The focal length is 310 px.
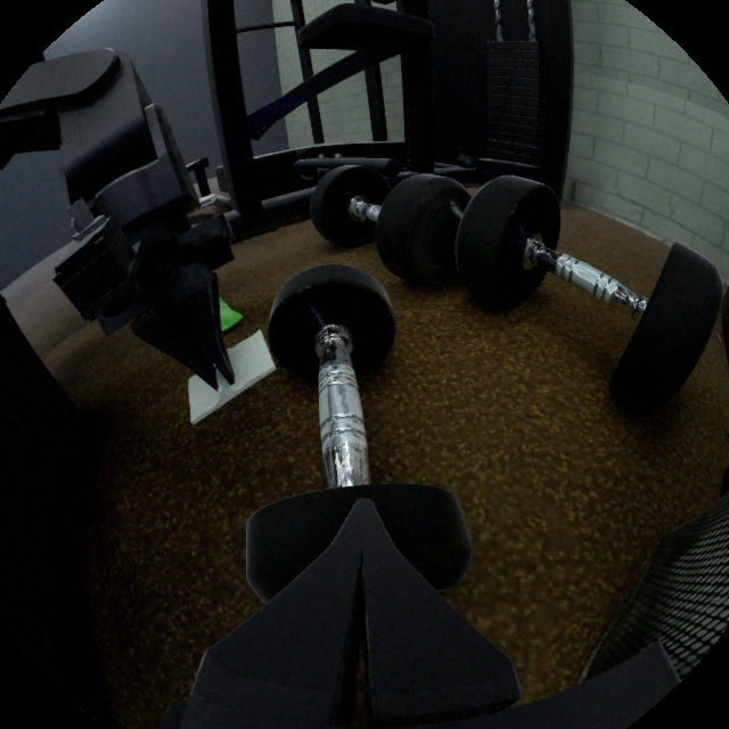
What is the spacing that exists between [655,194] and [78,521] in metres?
1.518

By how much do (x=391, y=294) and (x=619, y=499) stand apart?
35.1 cm

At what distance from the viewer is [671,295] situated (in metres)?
0.147

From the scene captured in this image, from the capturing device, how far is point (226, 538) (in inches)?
7.28

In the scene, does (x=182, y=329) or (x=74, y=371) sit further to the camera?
(x=74, y=371)

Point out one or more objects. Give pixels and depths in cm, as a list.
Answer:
- white rectangular sheet (203,398): 20.7 cm
- large black dumbbell (521,221): 27.0 cm

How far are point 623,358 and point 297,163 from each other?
3.050 ft

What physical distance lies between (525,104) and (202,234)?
1.116m

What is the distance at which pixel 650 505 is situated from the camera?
160 mm

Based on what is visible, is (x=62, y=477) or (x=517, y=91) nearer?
(x=62, y=477)

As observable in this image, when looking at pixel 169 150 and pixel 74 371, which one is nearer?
pixel 169 150

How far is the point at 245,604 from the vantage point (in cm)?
15.0

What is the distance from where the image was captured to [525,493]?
0.195 meters

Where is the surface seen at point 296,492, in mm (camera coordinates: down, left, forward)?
(95, 50, 213)

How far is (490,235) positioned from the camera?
27.1cm

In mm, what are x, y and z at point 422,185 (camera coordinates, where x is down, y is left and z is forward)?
(-206, -66, 310)

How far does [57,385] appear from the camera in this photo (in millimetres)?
197

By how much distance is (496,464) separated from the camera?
217 mm
